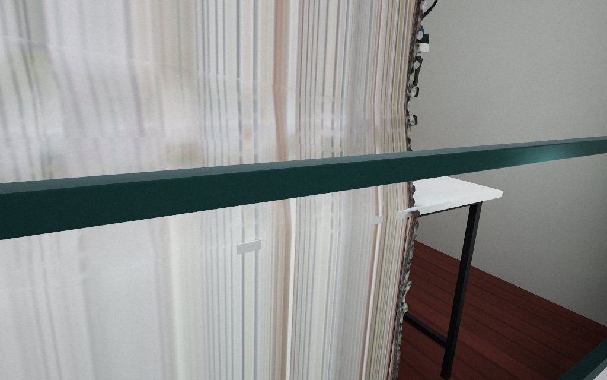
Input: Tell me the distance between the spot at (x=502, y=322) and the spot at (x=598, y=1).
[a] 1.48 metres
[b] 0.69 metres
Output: a
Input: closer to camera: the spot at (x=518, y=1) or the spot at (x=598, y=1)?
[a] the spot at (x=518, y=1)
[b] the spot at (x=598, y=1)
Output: b
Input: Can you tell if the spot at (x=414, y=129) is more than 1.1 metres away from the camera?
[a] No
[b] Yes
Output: b
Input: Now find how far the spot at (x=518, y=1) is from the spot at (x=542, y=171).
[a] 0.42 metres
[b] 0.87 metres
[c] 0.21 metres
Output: b
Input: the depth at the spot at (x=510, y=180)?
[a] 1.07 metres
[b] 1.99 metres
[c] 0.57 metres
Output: b
